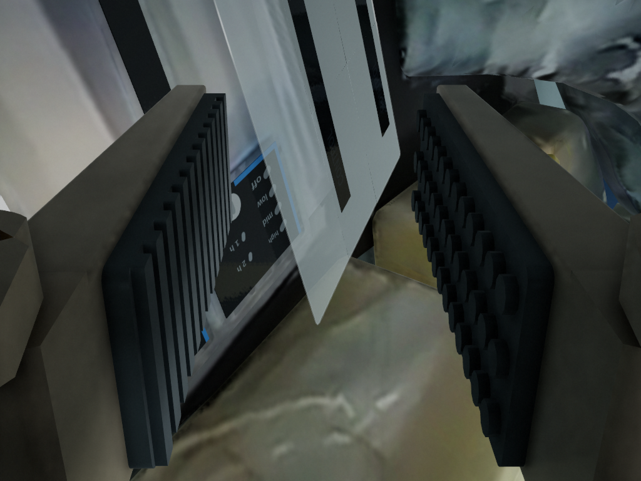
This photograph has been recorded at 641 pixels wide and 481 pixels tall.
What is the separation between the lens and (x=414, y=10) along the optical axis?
28.5 cm

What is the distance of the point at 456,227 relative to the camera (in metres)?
0.078

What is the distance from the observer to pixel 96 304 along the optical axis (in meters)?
0.050

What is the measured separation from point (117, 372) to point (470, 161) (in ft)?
0.133

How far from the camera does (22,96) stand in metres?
0.139

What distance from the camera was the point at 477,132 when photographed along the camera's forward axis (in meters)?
0.079

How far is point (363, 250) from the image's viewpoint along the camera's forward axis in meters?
0.303

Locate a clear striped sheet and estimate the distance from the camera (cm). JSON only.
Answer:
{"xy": [297, 138], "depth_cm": 22.0}

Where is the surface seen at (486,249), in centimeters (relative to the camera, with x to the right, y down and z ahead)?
(1.4, 0.1, 6.1)

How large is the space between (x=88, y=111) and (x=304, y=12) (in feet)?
0.300

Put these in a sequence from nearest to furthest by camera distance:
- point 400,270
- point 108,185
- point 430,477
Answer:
point 108,185 → point 430,477 → point 400,270

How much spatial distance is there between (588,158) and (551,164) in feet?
1.131

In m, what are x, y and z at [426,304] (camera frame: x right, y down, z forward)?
(0.039, 0.023, 0.258)

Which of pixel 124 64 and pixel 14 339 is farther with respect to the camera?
pixel 124 64

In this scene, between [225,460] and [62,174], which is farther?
[225,460]

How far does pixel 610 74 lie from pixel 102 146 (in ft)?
0.656

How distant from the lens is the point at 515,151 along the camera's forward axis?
0.073 meters

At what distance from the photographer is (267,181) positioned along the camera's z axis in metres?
0.212
